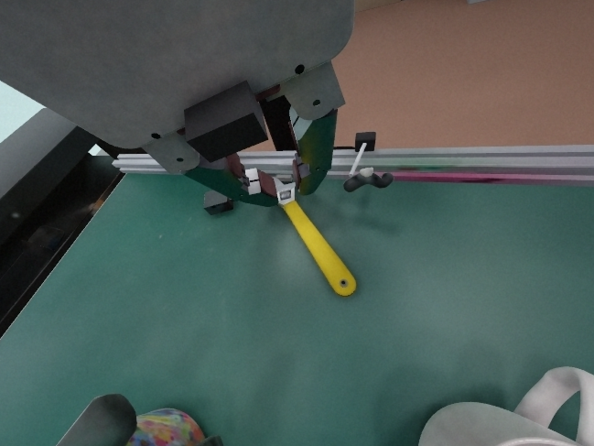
Between the surface at (54, 319) and the yellow adjustable wrench seen at (311, 234), the distance is forty centimetres.
From the look of it, the yellow adjustable wrench seen at (311, 234) is twenty-seven centimetres from the camera.
The distance separating the surface at (174, 387) and the surface at (229, 25) is roughly thirty-one centimetres.
